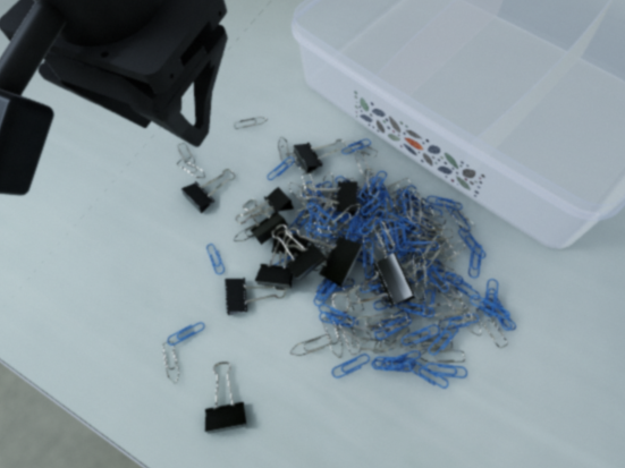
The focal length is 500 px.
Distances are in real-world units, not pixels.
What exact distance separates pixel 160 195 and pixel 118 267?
6.9 cm

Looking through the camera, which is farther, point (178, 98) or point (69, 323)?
point (69, 323)

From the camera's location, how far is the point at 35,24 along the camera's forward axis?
0.684ft

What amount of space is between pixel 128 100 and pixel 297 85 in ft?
0.768

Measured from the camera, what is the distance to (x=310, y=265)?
350 millimetres

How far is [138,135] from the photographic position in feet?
1.449

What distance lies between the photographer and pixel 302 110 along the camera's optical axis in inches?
17.43

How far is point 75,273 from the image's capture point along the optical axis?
1.263 ft

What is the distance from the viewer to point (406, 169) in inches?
16.08

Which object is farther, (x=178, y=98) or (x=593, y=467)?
(x=593, y=467)

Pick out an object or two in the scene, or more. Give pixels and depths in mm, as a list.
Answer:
- clear plastic compartment container [428,59]: 424 mm
- black binder clip [220,417]: 326 mm

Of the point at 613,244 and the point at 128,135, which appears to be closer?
the point at 613,244

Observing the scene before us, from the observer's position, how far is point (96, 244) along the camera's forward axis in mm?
395

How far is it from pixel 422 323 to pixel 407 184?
115 mm

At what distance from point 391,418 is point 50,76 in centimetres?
28.8

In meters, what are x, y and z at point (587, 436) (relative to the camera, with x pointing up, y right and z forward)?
(-0.124, 0.169, 0.315)

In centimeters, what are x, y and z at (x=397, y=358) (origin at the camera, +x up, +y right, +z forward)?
(-8.2, 5.6, 33.6)

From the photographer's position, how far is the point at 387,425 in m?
0.324
